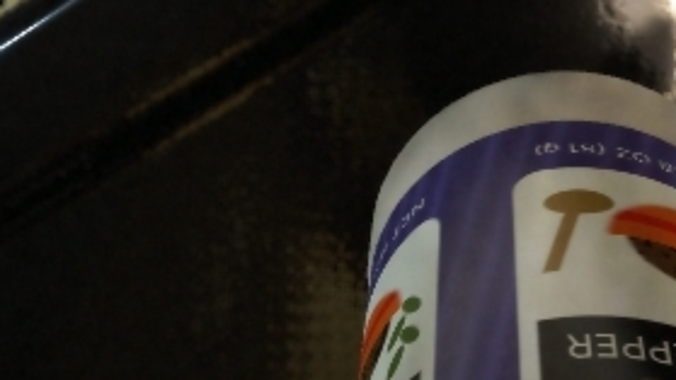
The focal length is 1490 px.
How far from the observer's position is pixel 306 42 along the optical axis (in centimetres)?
21.0

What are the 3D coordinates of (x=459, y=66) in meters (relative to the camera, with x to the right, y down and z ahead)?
(0.017, -0.018, 0.211)

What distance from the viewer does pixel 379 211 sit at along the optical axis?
7.01 inches

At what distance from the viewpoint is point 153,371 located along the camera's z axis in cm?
24.1

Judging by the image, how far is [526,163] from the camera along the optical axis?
0.517ft

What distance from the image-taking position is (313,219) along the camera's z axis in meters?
0.23

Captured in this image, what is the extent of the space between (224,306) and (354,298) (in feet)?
0.07

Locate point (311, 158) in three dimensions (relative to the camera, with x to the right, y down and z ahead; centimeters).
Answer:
(-0.4, -0.5, 22.0)

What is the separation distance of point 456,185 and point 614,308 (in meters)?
0.03

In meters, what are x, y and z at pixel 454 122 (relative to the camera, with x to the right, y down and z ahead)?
(0.013, -0.008, 0.173)

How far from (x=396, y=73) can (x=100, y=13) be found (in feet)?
0.14

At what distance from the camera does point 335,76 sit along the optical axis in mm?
213

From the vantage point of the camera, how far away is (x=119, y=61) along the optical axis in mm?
209

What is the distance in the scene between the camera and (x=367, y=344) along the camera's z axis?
6.17 inches

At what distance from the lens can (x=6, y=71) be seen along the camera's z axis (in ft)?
0.69
